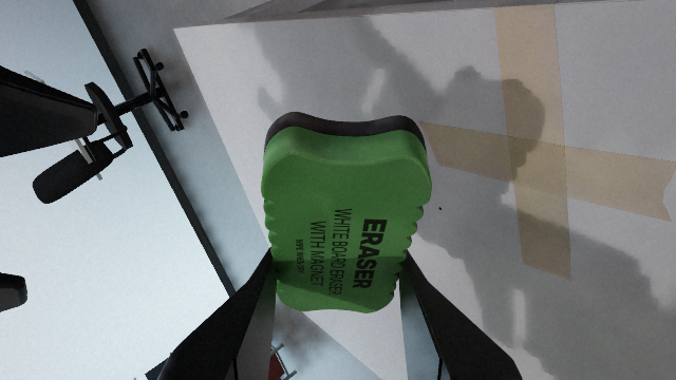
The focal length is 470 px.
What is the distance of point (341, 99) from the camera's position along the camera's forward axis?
0.967 feet

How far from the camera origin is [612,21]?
0.148 metres

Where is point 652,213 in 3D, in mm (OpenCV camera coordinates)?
(114, 9, 170)

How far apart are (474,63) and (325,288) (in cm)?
11.8

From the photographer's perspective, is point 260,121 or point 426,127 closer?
point 426,127

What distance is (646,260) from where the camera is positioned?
18.2cm

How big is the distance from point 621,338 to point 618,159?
3.65 inches

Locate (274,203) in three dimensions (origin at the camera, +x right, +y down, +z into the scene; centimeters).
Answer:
(-2.1, 0.4, 15.6)

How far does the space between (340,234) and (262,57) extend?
0.220m

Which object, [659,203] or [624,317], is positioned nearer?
[659,203]

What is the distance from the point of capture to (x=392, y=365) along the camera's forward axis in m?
0.471

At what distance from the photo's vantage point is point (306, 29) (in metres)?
0.285

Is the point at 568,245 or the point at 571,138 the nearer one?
the point at 571,138

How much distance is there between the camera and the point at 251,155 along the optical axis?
1.580 ft

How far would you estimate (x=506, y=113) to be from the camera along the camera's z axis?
199mm

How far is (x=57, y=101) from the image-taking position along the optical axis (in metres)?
0.142

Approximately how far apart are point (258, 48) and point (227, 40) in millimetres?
51
